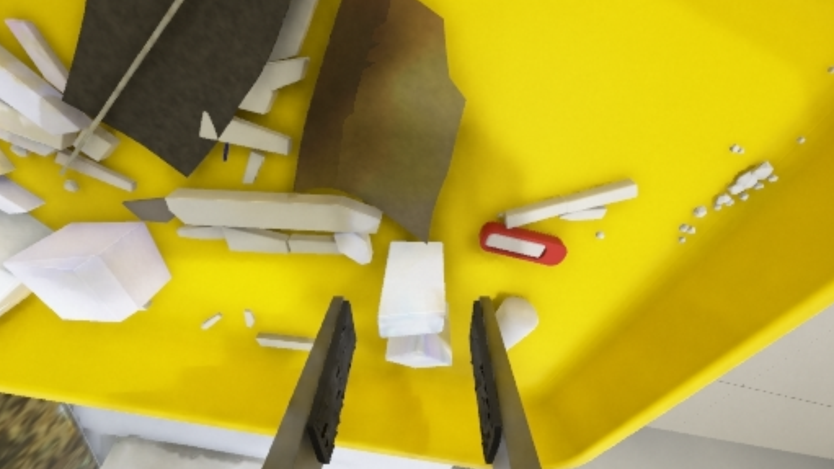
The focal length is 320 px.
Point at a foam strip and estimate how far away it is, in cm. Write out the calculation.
Location: (527, 214)
Opposite edges: (506, 226), (636, 192)
Span in the image = sqrt((636 - 506)^2 + (226 - 192)^2) = 134 px
True span: about 5.1 cm
Distance from the camera = focal length * true span / span in the image = 320 * 5.1 / 134 = 12.2 cm
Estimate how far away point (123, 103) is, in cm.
10.7
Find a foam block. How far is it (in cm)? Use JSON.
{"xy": [105, 286], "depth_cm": 12.4}
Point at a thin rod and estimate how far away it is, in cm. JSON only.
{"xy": [95, 123], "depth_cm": 10.6}
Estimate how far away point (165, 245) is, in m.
0.14
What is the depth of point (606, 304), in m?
0.16
